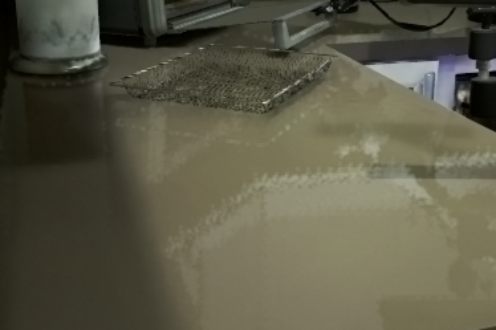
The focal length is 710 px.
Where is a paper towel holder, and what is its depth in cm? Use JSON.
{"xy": [39, 68], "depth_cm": 113.6}
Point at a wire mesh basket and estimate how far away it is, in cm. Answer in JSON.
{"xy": [305, 80], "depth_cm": 105.0}
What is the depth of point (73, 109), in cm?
96.0
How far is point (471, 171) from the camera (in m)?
0.757
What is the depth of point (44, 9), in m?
1.120
